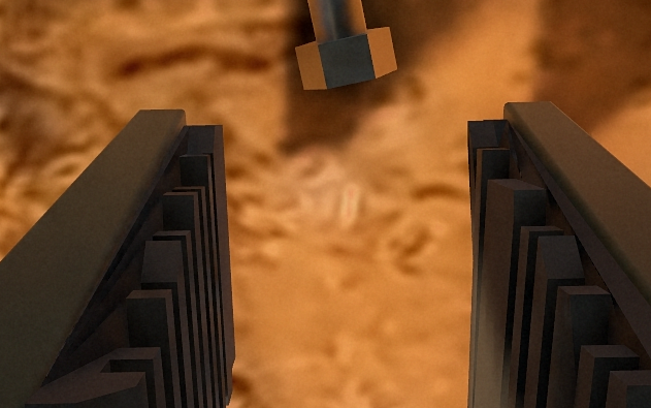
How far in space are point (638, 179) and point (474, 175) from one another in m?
0.01

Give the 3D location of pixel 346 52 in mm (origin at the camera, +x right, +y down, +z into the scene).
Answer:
(2, -17, 99)

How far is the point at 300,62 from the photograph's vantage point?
0.10m

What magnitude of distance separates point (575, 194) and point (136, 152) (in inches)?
1.22

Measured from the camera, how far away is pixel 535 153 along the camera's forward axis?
65 mm

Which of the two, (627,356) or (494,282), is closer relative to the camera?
(627,356)

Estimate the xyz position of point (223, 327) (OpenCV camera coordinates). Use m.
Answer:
(-0.008, 0.010, 0.073)

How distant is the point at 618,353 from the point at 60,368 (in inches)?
0.98

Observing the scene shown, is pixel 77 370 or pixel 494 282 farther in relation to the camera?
pixel 494 282

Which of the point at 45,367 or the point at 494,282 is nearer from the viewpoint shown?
the point at 45,367

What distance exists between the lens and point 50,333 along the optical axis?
40mm

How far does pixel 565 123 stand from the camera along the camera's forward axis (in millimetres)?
69

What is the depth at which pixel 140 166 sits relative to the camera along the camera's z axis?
0.06 m

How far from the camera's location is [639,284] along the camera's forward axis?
0.04 m

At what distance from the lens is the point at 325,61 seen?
99mm

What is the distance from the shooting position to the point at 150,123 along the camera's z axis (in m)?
0.07

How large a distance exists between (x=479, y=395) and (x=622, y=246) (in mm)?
24

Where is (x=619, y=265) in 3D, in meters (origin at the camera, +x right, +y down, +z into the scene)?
(0.015, 0.003, 0.047)

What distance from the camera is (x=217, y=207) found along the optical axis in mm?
70
